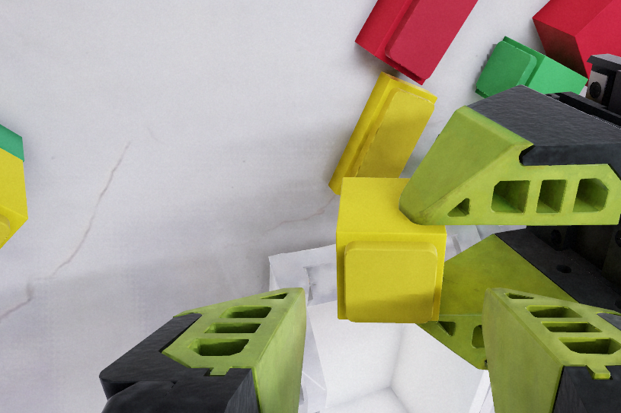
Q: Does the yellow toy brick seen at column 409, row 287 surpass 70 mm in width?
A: No
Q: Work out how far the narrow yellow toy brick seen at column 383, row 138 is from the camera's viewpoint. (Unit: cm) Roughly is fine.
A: 27
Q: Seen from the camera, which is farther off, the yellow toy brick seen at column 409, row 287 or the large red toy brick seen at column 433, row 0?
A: large red toy brick
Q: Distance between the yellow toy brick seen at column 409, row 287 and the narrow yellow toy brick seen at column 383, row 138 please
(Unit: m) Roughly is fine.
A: 0.13
